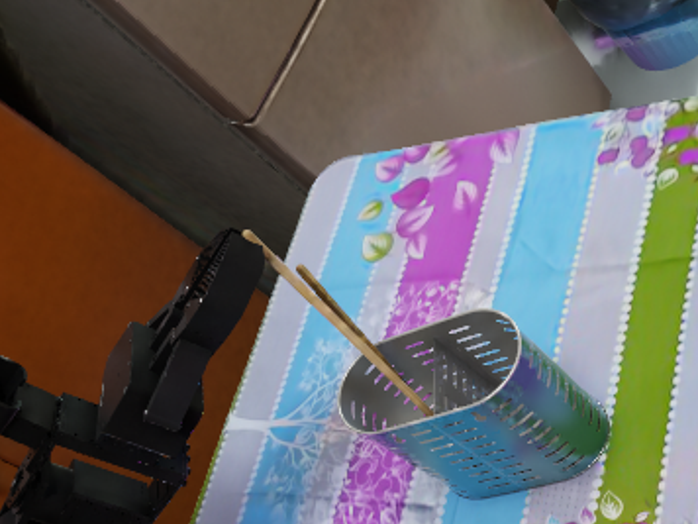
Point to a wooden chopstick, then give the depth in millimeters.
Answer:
(316,303), 626 millimeters

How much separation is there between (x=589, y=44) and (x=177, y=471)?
5.350 ft

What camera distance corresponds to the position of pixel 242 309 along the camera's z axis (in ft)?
1.935

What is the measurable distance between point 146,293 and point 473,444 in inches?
32.37

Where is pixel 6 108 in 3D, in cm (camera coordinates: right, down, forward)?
(-45.4, -20.3, 124.7)

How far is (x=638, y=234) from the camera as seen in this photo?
79.1 cm

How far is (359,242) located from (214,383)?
22.33 inches

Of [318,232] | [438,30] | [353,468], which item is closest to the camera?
[353,468]

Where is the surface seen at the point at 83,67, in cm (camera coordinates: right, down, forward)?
(-36.0, -26.3, 127.9)

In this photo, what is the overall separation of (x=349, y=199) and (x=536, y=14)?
0.765m

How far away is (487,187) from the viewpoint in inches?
36.52

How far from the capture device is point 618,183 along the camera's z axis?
0.830 meters

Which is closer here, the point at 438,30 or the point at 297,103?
the point at 297,103

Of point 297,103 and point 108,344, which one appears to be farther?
point 108,344

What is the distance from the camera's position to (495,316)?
66.8 cm

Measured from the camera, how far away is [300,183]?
52.98 inches

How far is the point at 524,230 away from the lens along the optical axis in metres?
0.870

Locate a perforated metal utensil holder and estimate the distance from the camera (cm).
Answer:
(506, 438), 66.7 cm

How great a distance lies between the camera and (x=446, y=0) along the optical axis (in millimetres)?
1462
